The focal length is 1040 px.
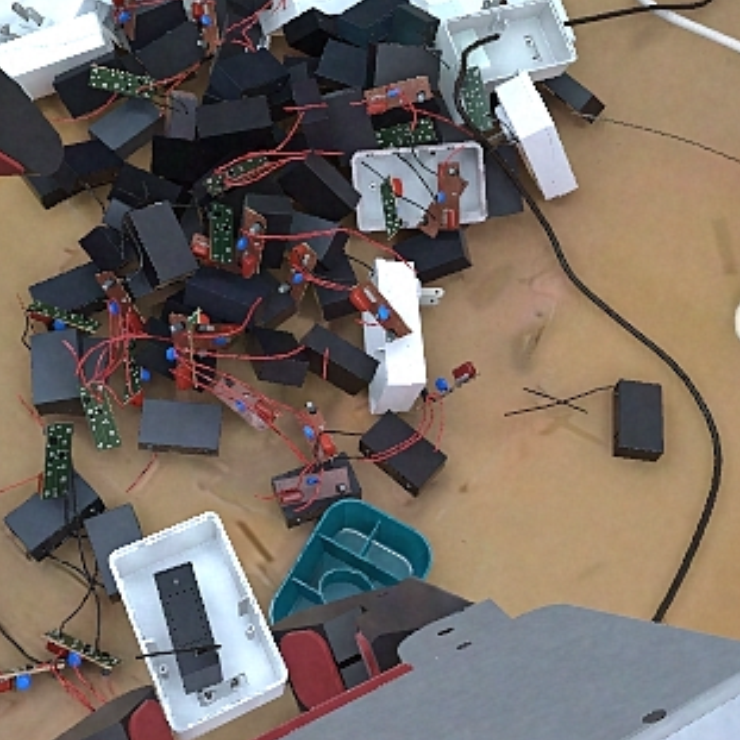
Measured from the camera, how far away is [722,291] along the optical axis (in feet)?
2.380

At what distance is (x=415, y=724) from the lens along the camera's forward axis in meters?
0.267

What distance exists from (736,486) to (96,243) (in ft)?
1.405

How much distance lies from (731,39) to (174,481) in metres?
0.562

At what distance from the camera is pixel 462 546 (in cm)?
63.3

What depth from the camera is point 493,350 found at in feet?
2.275

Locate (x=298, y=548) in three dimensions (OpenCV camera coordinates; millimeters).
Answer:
(-42, 105, 626)

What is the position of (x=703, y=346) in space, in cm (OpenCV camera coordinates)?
(22.7, -1.6, 70.4)

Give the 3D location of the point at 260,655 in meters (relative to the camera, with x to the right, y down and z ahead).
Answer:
(-0.049, 0.128, 0.480)

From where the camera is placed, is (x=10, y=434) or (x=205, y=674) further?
(x=10, y=434)

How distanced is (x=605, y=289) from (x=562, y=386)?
0.278 ft

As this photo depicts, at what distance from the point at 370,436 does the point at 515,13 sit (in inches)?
12.66

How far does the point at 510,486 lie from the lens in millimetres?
651

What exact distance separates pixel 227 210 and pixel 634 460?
305mm

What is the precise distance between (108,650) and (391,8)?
0.462 m

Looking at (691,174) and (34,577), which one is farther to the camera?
(691,174)

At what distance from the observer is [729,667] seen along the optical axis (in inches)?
8.83

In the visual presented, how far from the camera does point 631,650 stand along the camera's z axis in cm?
25.7

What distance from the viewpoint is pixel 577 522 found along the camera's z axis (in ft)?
2.111

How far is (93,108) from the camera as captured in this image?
2.394ft

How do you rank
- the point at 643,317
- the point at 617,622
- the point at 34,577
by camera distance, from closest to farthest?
the point at 617,622, the point at 34,577, the point at 643,317

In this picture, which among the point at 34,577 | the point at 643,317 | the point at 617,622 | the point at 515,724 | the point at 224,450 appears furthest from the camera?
the point at 643,317

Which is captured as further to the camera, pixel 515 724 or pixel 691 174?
pixel 691 174
